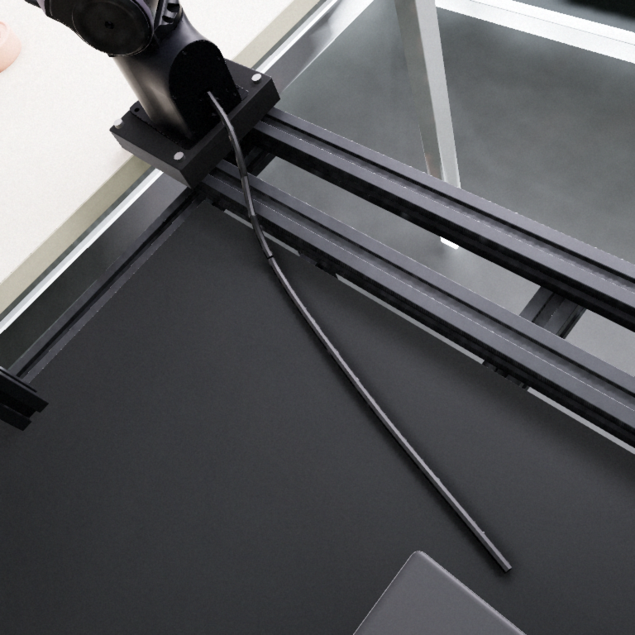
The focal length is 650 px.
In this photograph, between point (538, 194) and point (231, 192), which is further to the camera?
point (538, 194)

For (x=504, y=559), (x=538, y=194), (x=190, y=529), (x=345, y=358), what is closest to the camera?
(x=504, y=559)

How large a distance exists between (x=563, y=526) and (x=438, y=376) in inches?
4.92

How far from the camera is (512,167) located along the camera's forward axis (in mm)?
1428

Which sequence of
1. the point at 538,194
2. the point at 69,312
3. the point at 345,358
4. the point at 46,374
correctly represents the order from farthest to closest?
1. the point at 538,194
2. the point at 69,312
3. the point at 46,374
4. the point at 345,358

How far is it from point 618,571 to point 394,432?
154mm

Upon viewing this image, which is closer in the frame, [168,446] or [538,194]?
[168,446]

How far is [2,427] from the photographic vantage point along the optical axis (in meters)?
0.543

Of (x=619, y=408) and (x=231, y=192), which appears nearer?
(x=619, y=408)

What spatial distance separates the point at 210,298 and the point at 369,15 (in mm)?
1541

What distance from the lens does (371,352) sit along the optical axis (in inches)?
18.95

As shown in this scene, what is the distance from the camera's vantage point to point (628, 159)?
1355 millimetres

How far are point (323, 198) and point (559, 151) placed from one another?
0.535 m

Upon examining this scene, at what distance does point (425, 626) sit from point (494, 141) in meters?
1.330

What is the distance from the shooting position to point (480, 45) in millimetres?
1641

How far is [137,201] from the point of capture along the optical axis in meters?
1.588

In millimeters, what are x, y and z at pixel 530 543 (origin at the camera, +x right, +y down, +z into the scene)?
(128, 136, 389)

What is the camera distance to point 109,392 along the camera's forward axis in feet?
1.739

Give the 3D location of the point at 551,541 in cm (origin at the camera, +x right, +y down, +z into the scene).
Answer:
(14.0, 13.4, 38.6)

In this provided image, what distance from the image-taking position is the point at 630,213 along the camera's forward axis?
4.240 feet

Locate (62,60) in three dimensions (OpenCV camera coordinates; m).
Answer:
(-0.294, -0.296, 0.745)

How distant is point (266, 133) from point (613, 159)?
40.82 inches

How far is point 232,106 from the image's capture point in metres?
0.579
